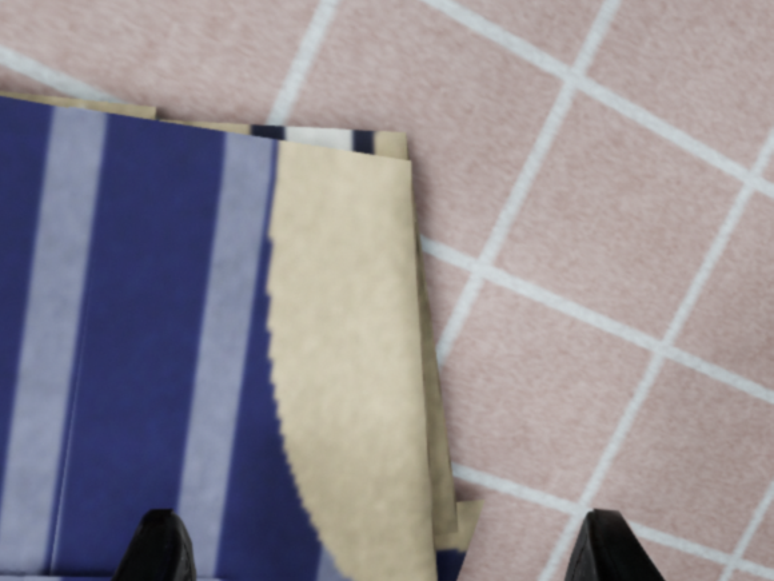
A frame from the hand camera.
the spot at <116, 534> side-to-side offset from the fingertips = left: 1.7 inches
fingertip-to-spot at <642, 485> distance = 3.6 inches
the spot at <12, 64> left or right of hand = left
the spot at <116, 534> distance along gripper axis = 0.6 inches
